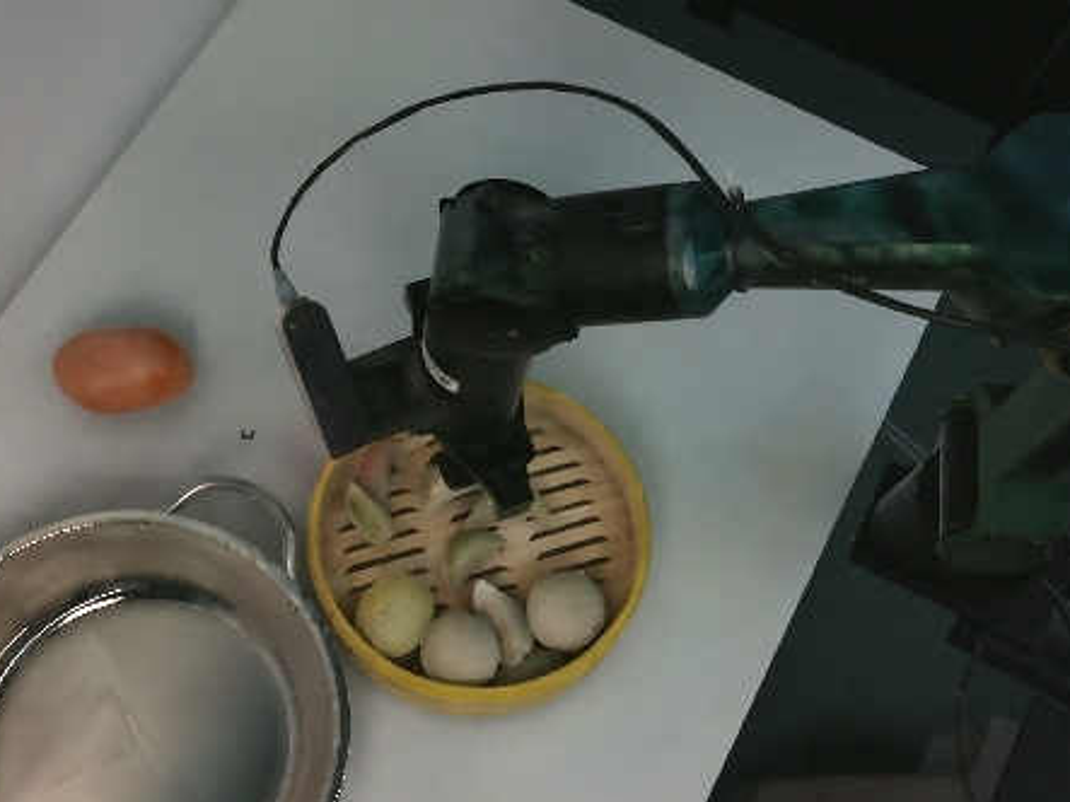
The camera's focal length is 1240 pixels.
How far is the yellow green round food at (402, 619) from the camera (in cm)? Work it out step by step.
Actual span ≈ 4.8 cm
Edge pixels: (369, 587), (422, 639)
Span in the image = √((422 - 369)² + (639 - 587)²) = 74 px
Distance = focal length · actual span / span in the image = 1240 · 4.8 / 74 = 80.4 cm
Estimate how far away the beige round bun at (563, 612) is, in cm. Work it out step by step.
Actual span ≈ 5.1 cm
Edge pixels: (537, 639), (593, 583)
Span in the image = √((593 - 537)² + (639 - 583)²) = 79 px
Distance = focal length · actual span / span in the image = 1240 · 5.1 / 79 = 80.1 cm
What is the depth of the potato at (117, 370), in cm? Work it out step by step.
Actual span ≈ 9.3 cm
Edge pixels: (53, 370), (195, 370)
Span in the image = 195 - 53 = 142 px
Distance = focal length · actual span / span in the image = 1240 · 9.3 / 142 = 81.2 cm
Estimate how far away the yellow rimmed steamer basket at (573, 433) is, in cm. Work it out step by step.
Actual span ≈ 21.9 cm
Edge pixels: (328, 622), (644, 498)
Span in the image = √((644 - 328)² + (622 - 498)²) = 339 px
Distance = focal length · actual span / span in the image = 1240 · 21.9 / 339 = 80.1 cm
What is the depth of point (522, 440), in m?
0.679
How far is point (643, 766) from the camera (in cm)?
81.0
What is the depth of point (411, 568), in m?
0.820
